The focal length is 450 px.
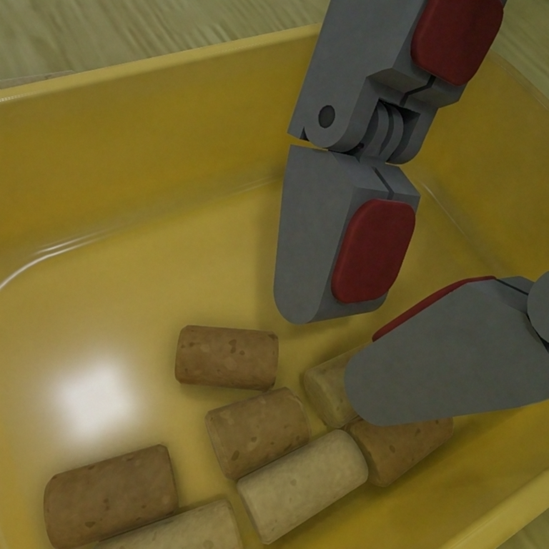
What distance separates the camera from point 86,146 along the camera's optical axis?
0.523 ft

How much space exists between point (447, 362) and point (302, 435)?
6.3cm

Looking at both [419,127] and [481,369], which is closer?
[481,369]

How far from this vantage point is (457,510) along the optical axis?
0.11m

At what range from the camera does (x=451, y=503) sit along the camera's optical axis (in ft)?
0.37

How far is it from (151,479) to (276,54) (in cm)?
15.1

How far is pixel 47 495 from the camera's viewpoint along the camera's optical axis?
0.12 m

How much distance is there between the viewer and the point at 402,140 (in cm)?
13.5

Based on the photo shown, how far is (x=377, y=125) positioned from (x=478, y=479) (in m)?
0.10

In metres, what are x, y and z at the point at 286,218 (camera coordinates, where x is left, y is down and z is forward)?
(-0.003, -0.017, 0.133)

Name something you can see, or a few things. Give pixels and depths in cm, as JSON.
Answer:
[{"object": "light beige cork", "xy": [304, 490], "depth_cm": 13.4}, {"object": "brown cork", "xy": [230, 367], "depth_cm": 14.9}]

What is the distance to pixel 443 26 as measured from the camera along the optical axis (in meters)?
0.10

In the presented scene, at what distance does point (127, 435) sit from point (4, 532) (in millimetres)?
43

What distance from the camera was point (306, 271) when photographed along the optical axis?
0.420ft

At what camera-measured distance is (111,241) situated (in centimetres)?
18.7

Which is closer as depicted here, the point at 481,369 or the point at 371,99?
the point at 481,369

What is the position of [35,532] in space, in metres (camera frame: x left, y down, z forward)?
(0.073, 0.079, 0.137)

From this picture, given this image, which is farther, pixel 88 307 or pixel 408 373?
pixel 88 307
